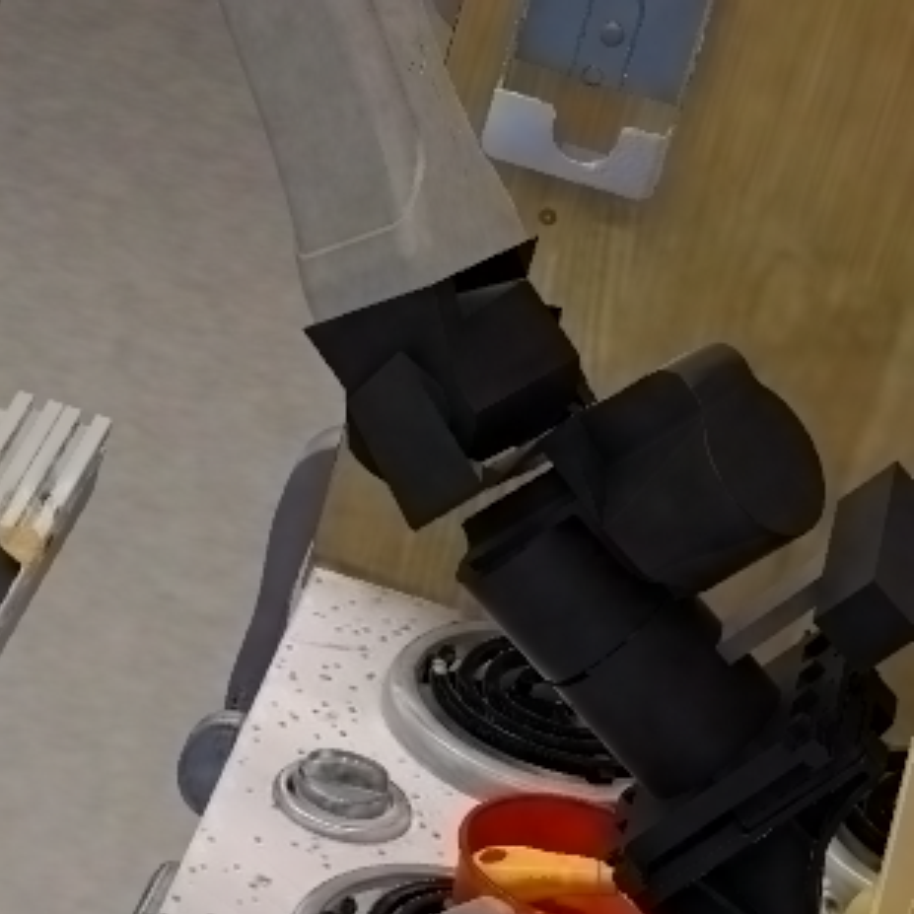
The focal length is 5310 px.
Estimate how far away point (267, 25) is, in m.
1.763
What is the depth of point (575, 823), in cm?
197.4
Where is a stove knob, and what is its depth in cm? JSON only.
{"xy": [347, 797], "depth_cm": 201.2}
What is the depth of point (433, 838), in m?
2.022
